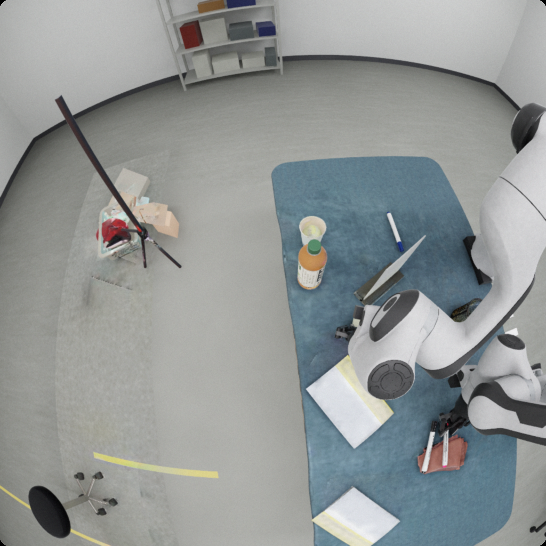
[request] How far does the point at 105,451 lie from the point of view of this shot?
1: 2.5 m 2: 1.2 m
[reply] 2
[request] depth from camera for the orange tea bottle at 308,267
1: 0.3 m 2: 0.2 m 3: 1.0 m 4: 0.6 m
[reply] 4
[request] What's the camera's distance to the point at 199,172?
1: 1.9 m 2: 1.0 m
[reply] 1
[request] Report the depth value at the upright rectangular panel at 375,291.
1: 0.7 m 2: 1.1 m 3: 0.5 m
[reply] 1
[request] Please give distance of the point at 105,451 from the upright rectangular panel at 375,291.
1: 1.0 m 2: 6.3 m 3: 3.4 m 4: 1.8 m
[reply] 4
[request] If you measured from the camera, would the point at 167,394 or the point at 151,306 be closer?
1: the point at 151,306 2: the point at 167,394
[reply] 2
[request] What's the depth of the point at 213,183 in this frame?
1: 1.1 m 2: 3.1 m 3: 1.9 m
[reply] 3
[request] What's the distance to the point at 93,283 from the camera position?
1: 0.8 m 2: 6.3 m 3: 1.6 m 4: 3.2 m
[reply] 3
